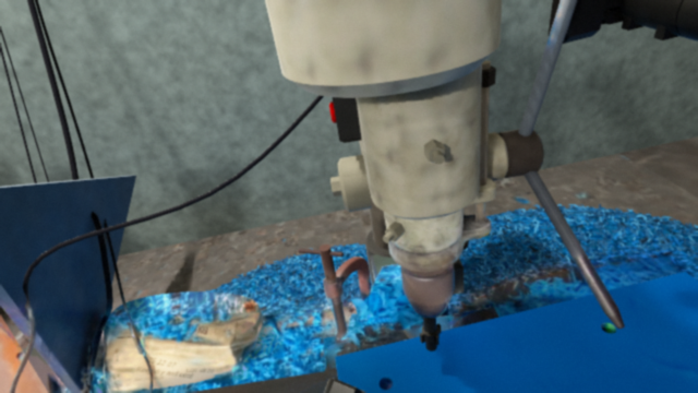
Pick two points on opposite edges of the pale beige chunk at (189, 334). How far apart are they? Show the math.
Real size ~ 36.5 cm
Opposite edges: (142, 346), (262, 316)
Apparent size = sqrt((262 - 142)**2 + (346 - 316)**2) = 124 px
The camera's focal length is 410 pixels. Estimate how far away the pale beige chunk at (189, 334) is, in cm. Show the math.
Depth = focal length * real size / apparent size = 410 * 36.5 / 124 = 120.7 cm
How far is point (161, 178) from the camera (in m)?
1.738
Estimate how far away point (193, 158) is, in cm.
171.6
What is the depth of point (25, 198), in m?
0.918
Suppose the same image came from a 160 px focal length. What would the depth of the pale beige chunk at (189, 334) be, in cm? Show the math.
Depth = focal length * real size / apparent size = 160 * 36.5 / 124 = 47.1 cm
